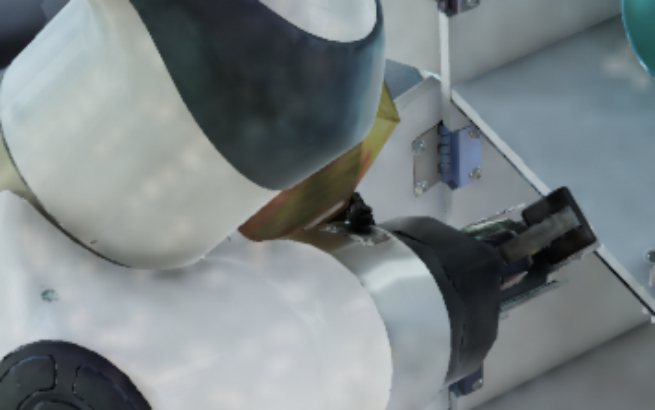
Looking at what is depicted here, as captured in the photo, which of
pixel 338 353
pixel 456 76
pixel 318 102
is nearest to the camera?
pixel 318 102

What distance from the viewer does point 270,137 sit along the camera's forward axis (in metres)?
0.53

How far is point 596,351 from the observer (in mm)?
1147

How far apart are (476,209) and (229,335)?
1.516ft

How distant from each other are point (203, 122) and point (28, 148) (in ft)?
0.23

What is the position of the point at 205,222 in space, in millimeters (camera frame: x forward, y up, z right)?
(562, -6, -41)

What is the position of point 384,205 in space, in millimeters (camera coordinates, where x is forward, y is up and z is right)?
(949, -1, 32)

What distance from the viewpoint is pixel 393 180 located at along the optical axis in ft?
3.09

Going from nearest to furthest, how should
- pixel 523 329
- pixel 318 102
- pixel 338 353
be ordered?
pixel 318 102, pixel 338 353, pixel 523 329

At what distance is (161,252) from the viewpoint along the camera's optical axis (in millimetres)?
569

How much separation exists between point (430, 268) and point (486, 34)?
0.872ft

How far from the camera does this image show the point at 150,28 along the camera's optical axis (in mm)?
516

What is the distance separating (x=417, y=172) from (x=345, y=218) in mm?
284

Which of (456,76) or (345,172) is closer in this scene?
(345,172)

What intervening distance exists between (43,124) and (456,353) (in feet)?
0.68

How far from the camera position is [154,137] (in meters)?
0.53

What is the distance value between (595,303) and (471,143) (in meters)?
0.22

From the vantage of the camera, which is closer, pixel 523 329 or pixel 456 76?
pixel 456 76

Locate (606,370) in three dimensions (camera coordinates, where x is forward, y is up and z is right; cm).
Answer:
(113.5, -11.2, 18.8)

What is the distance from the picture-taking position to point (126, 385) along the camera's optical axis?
20.22 inches

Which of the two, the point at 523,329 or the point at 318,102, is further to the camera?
the point at 523,329

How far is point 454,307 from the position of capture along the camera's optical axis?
26.18 inches

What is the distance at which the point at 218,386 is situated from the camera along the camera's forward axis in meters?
0.53
